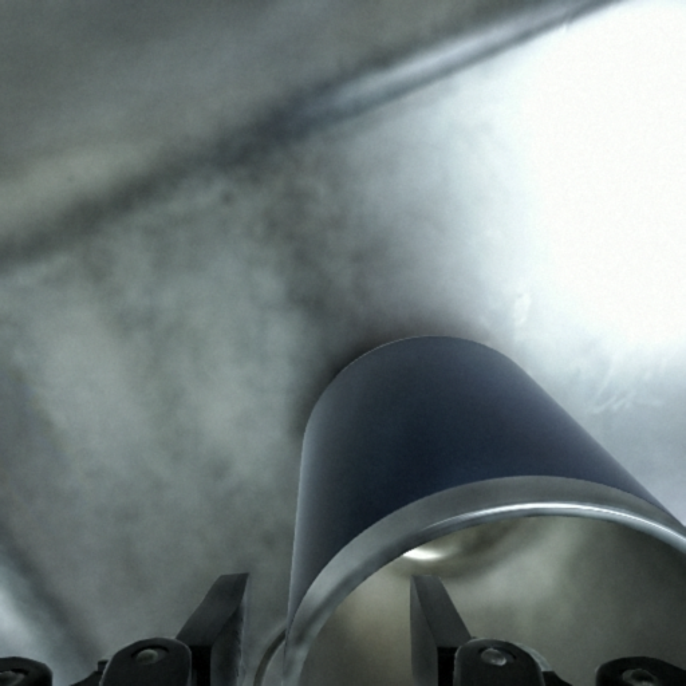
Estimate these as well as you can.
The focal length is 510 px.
The TCP, moving up or down in the tool frame to center on the spot at pixel (643, 434), needs to go 0.037 m up.
Per the wrist feed, pointing the jaws at the spot at pixel (649, 8) needs a move up.
Along the tool axis, the spot at pixel (643, 434) sits beyond the tool tip by 0.067 m.
To be level with the spot at pixel (564, 32), the gripper must still advance 0.015 m.
